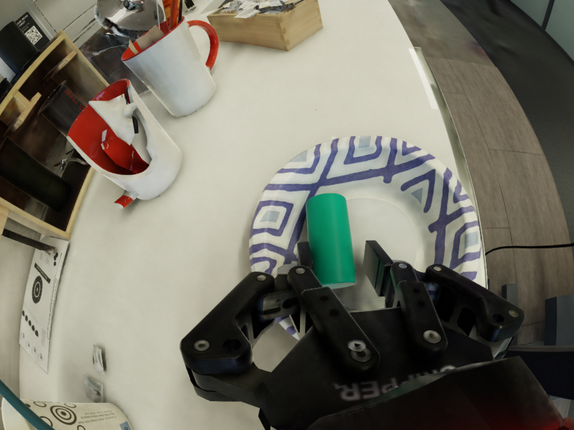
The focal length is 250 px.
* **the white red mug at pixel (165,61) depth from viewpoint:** 0.223 m
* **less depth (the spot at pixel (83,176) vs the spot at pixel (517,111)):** the spot at pixel (83,176)
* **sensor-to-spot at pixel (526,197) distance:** 0.908 m
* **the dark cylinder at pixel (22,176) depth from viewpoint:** 0.211 m
